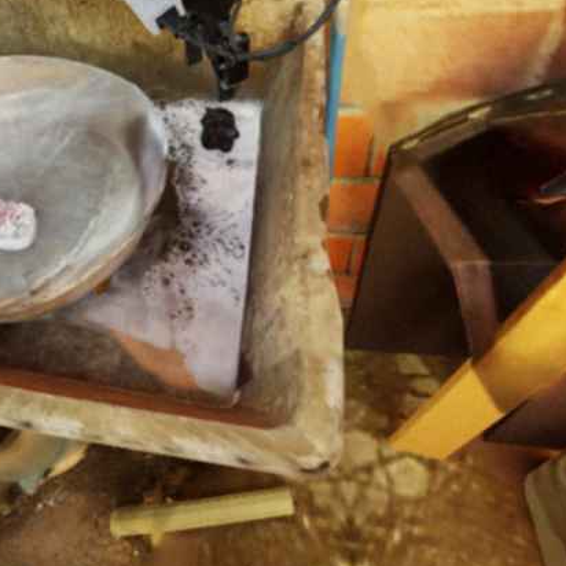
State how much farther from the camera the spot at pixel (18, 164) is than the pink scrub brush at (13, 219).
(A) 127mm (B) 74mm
B
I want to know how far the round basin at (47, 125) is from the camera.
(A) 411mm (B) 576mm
B
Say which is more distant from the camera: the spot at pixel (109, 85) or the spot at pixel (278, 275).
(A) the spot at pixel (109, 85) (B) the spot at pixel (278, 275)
A
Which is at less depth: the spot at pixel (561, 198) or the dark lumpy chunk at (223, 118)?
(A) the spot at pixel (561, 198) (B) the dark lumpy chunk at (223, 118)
B
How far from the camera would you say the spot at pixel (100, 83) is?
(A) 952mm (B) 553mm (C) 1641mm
B
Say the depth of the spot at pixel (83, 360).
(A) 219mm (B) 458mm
B
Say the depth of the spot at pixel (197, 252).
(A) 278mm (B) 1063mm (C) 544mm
C
